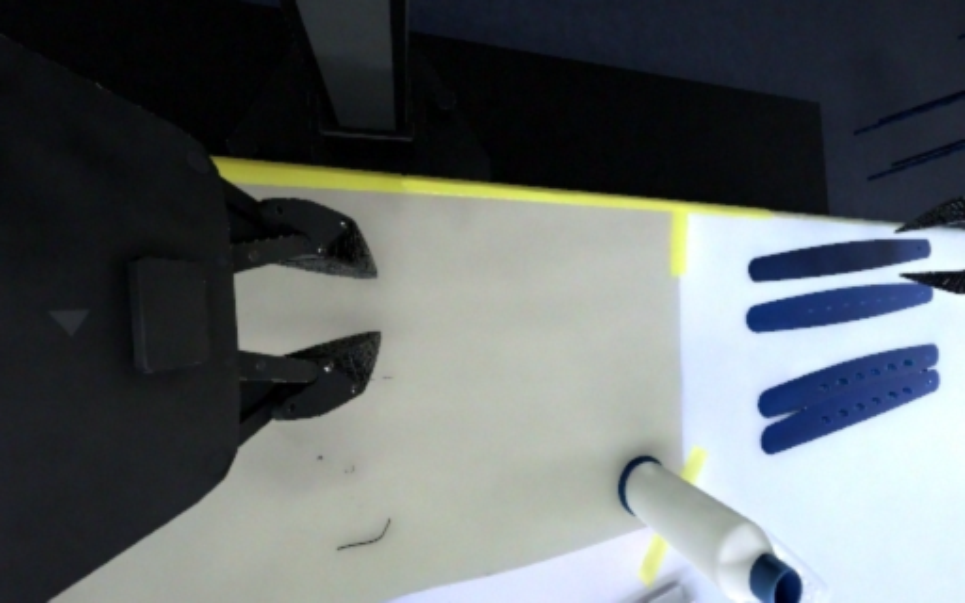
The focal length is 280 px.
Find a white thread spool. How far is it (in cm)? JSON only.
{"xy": [722, 558], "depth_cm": 18.8}
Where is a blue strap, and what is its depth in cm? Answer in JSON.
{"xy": [773, 406], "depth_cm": 33.3}
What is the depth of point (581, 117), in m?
1.154
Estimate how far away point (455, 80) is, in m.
1.016
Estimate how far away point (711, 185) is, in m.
1.338
